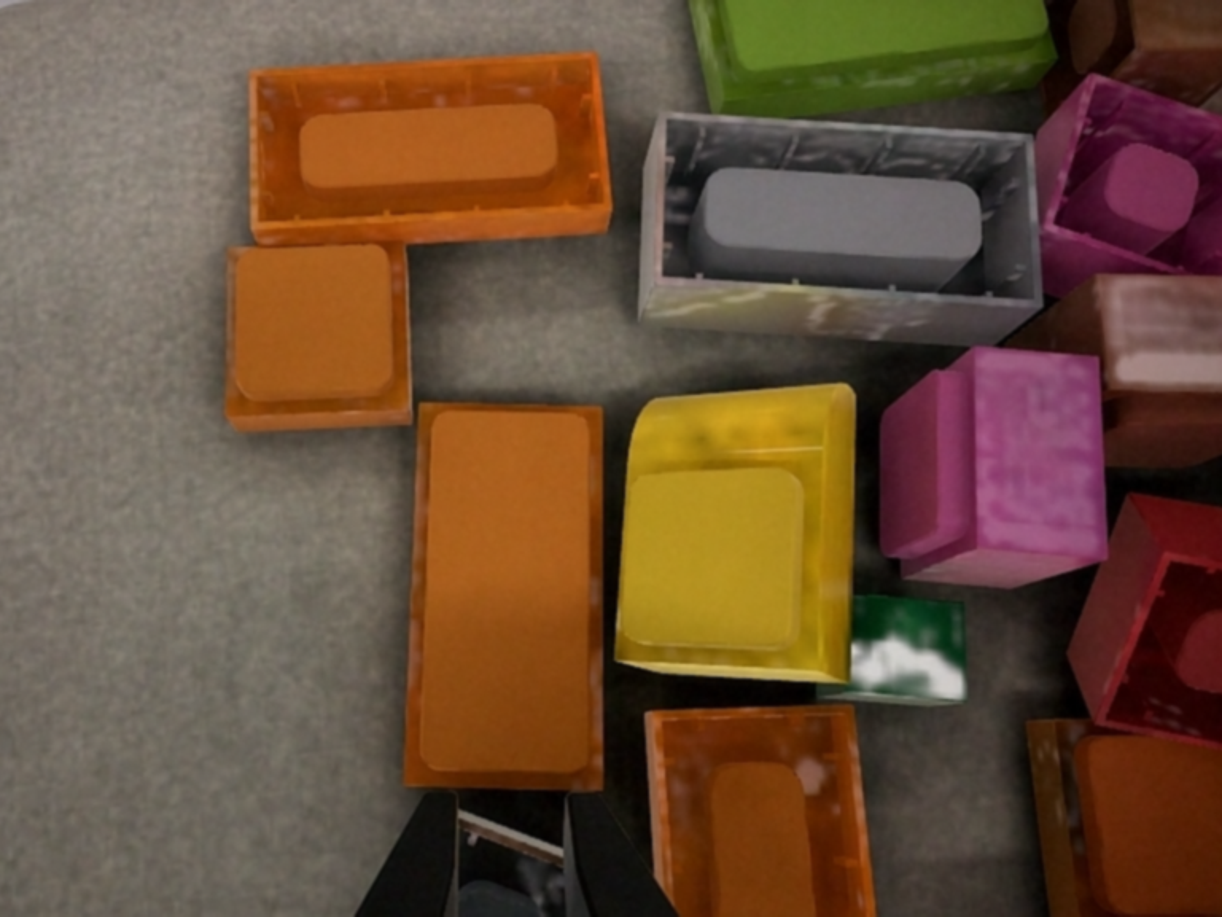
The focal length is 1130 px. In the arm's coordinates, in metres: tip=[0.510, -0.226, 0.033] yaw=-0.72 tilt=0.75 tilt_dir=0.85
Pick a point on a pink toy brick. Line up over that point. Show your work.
Pink toy brick: pixel (1031, 452)
Where the gripper would land: (503, 803)
Gap right in the picture ~ 0.079 m
Gap up in the picture ~ 0.052 m
Picture right, in the arm's axes = (cos(yaw), sin(yaw)) = (cos(-0.72), sin(-0.72)) = (0.752, -0.659)
Picture up, in the arm's axes = (-sin(yaw), cos(yaw)) = (0.659, 0.752)
Move = gap right * picture right + gap up * picture up = 0.079 * (0.752, -0.659) + 0.052 * (0.659, 0.752) = (0.094, -0.013) m
New position = tip + move = (0.510, -0.226) + (0.094, -0.013) = (0.604, -0.239) m
Length of the move = sqrt(0.094**2 + (-0.013)**2) = 0.095 m
Lined up before the move (within 0.02 m)? 0.095 >= 0.02, so no
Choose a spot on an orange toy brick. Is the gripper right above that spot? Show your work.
Orange toy brick: pixel (522, 674)
Where the gripper would land: (503, 803)
Gap right in the picture ~ 0.003 m
Gap up in the picture ~ 0.020 m
Picture right, in the arm's axes = (cos(yaw), sin(yaw)) = (cos(-0.72), sin(-0.72)) = (0.752, -0.659)
Picture up, in the arm's axes = (-sin(yaw), cos(yaw)) = (0.659, 0.752)
Move = gap right * picture right + gap up * picture up = 0.003 * (0.752, -0.659) + 0.020 * (0.659, 0.752) = (0.015, 0.013) m
New position = tip + move = (0.510, -0.226) + (0.015, 0.013) = (0.525, -0.213) m
Length of the move = sqrt(0.015**2 + 0.013**2) = 0.01985 m
Lined up (within 0.02 m)? 0.01985 < 0.02, so yes
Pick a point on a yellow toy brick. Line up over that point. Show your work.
Yellow toy brick: pixel (772, 476)
Where the gripper would land: (503, 803)
Gap right in the picture ~ 0.039 m
Gap up in the picture ~ 0.048 m
Picture right, in the arm's axes = (cos(yaw), sin(yaw)) = (cos(-0.72), sin(-0.72)) = (0.752, -0.659)
Picture up, in the arm's axes = (-sin(yaw), cos(yaw)) = (0.659, 0.752)
Move = gap right * picture right + gap up * picture up = 0.039 * (0.752, -0.659) + 0.048 * (0.659, 0.752) = (0.061, 0.010) m
New position = tip + move = (0.510, -0.226) + (0.061, 0.010) = (0.571, -0.216) m
Length of the move = sqrt(0.061**2 + 0.010**2) = 0.062 m
Lined up before the move (within 0.02 m)? 0.062 >= 0.02, so no
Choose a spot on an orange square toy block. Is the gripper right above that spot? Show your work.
Orange square toy block: pixel (314, 370)
Where the gripper would land: (503, 803)
Gap right in the picture ~ -0.032 m
Gap up in the picture ~ 0.071 m
Picture right, in the arm's axes = (cos(yaw), sin(yaw)) = (cos(-0.72), sin(-0.72)) = (0.752, -0.659)
Picture up, in the arm's axes = (-sin(yaw), cos(yaw)) = (0.659, 0.752)
Move = gap right * picture right + gap up * picture up = -0.032 * (0.752, -0.659) + 0.071 * (0.659, 0.752) = (0.023, 0.074) m
New position = tip + move = (0.510, -0.226) + (0.023, 0.074) = (0.533, -0.152) m
Length of the move = sqrt(0.023**2 + 0.074**2) = 0.077 m
Lined up (within 0.02 m)? 0.077 >= 0.02, so no
